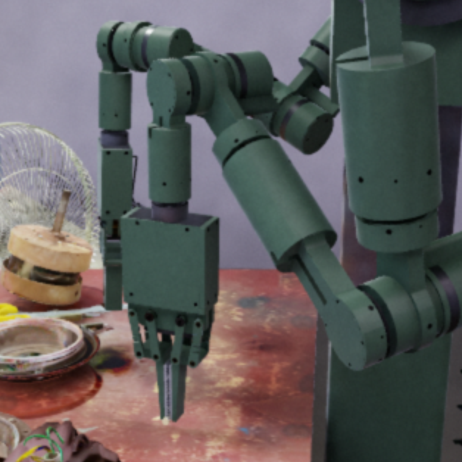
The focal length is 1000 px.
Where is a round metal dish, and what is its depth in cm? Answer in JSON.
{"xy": [16, 355], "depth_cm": 141.9}
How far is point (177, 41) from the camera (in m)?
1.218
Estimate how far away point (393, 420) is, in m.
1.246
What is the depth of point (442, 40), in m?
1.001
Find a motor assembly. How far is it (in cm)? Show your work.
Position in the image: (37, 255)
Edge pixels: (36, 302), (66, 188)
Span in pixels = √((66 − 36)² + (302 − 188)²) = 118 px
Actual span ≈ 18.6 cm
Depth = focal length × actual span ÷ span in pixels = 1000 × 18.6 ÷ 118 = 157.6 cm
